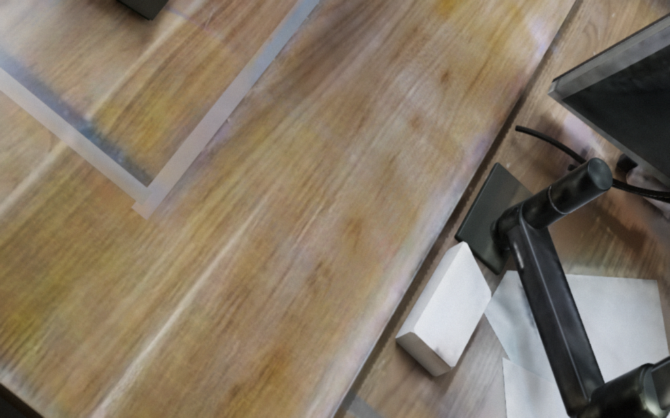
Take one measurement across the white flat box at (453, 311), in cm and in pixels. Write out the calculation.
True span ≈ 6.7 cm
Opposite edges: (422, 292), (476, 325)
Span in pixels = √((476 − 422)² + (325 − 292)²) = 63 px
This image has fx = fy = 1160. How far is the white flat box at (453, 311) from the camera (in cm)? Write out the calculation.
Distance = focal length × true span ÷ span in pixels = 1160 × 6.7 ÷ 63 = 123.4 cm
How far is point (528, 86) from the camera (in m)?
1.457
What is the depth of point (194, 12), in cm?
115.4
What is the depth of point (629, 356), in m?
1.373
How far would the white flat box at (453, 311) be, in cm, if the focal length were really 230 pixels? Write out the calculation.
Distance = focal length × true span ÷ span in pixels = 230 × 6.7 ÷ 63 = 24.5 cm
